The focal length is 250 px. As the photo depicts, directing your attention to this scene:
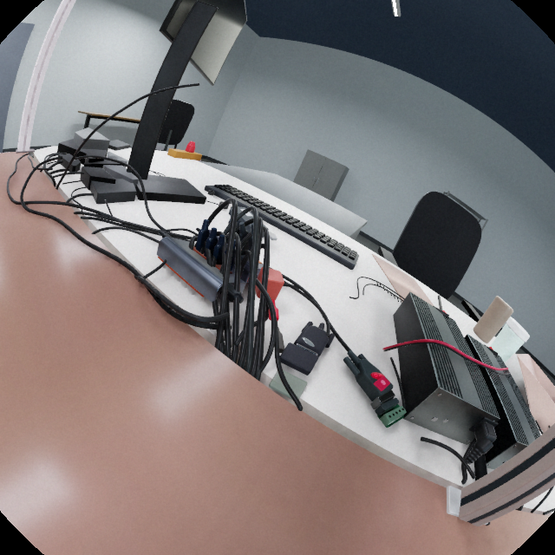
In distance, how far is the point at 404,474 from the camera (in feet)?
0.484

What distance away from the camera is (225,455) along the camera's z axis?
5.05 inches

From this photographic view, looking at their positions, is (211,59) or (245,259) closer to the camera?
(245,259)

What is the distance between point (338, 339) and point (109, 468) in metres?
0.255

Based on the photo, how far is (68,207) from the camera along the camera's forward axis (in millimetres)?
279

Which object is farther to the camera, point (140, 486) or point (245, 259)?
point (245, 259)

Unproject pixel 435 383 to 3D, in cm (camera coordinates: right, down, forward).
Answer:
(15.4, 10.3, 19.4)

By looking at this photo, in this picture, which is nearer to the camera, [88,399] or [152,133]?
[88,399]

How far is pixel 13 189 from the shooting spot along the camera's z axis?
242 mm

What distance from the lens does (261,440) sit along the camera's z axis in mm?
148

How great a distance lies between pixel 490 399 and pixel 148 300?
0.398 metres

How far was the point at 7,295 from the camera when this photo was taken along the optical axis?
127 mm

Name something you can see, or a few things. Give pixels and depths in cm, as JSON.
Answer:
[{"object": "hub", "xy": [206, 277], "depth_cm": 23.3}, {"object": "keyboard", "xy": [223, 193], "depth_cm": 60.1}, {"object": "cable", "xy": [139, 279], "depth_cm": 22.3}]

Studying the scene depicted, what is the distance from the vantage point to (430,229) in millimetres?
1148

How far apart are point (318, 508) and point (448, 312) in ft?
2.281

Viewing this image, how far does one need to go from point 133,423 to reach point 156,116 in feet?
1.727

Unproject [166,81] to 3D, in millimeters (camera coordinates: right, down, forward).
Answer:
(-221, -391, 358)

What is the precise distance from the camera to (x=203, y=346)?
0.201 m
